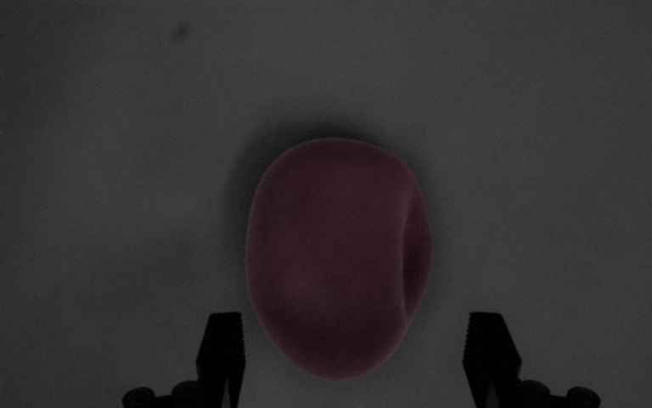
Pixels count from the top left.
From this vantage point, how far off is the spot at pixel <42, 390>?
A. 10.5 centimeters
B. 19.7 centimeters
B
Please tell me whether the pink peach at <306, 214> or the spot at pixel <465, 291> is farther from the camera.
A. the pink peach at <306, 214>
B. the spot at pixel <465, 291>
B
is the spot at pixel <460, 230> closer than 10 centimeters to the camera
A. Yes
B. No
B
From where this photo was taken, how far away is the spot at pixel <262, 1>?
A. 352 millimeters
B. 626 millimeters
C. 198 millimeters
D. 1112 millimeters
C
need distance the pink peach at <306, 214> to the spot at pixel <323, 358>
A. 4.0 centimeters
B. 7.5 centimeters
A
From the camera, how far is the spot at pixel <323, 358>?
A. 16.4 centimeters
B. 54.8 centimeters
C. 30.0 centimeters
A
